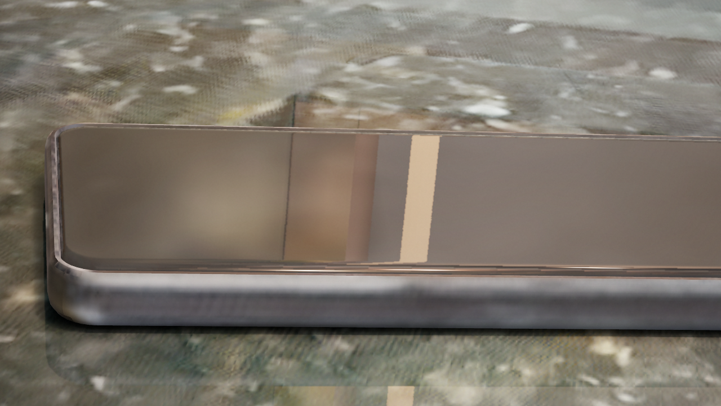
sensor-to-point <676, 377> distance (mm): 419
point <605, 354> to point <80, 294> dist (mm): 102
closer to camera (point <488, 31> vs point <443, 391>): point <443, 391>
